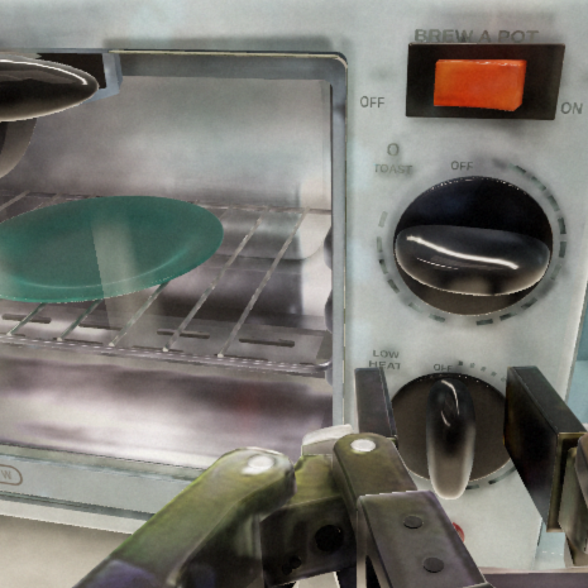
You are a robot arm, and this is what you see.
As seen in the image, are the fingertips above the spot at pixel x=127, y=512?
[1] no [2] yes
2
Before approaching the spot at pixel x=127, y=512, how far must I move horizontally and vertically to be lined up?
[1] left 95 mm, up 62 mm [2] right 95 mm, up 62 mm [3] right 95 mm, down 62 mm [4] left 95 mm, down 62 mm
4
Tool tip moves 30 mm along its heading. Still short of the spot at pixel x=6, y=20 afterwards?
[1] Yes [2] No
2
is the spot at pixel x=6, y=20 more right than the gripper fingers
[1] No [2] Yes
1
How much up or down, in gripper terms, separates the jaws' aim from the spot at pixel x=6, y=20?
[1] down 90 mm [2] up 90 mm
2
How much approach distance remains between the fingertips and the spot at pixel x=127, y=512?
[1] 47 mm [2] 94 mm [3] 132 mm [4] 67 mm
1
